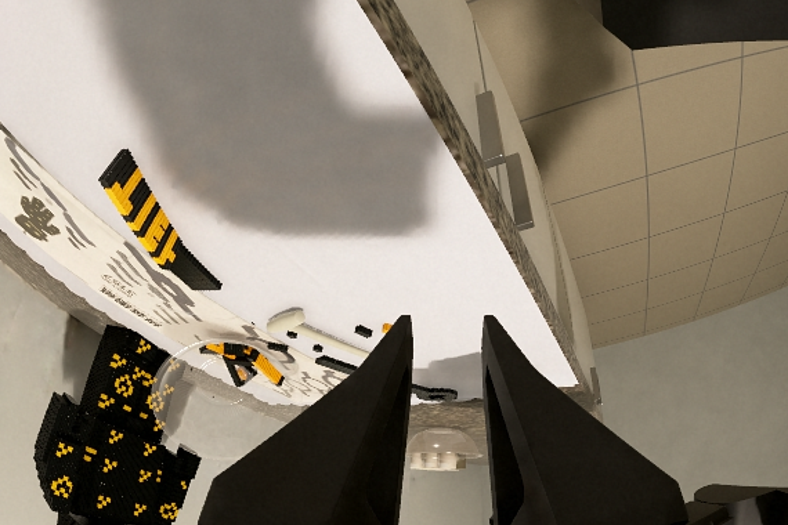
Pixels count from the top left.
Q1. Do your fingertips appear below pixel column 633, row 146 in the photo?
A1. yes

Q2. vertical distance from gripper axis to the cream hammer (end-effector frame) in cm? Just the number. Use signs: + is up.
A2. -11.1

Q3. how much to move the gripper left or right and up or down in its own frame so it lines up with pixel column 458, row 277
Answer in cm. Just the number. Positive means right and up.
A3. [0.6, -5.0]

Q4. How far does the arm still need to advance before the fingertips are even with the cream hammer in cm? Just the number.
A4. 10.6

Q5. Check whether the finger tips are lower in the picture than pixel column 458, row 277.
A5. yes

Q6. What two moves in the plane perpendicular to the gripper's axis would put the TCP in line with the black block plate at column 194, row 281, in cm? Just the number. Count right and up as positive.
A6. [-18.2, -6.4]

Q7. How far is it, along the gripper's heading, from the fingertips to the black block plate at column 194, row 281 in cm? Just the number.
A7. 9.3

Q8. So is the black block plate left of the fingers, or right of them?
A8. left

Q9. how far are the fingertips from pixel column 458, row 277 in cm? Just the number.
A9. 10.6

